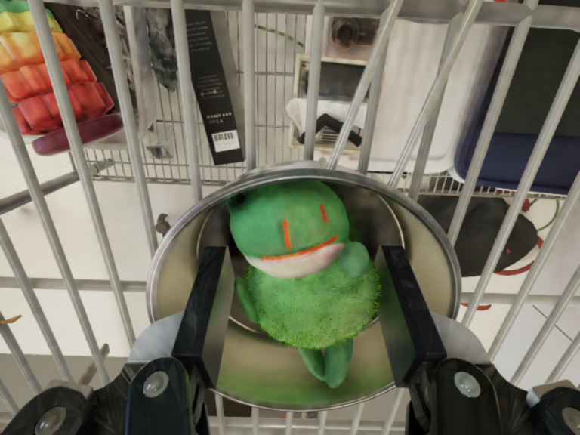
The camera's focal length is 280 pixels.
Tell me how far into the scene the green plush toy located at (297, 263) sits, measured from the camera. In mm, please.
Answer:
75mm.
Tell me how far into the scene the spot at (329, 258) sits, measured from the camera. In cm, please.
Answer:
The spot at (329, 258) sits about 7.8cm away.
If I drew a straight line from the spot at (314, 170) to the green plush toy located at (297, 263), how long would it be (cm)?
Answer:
That's roughly 2.5cm.
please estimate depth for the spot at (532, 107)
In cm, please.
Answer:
Maybe 44.6cm.
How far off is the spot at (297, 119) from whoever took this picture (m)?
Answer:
0.421m.
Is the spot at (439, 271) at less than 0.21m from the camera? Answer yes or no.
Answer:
Yes
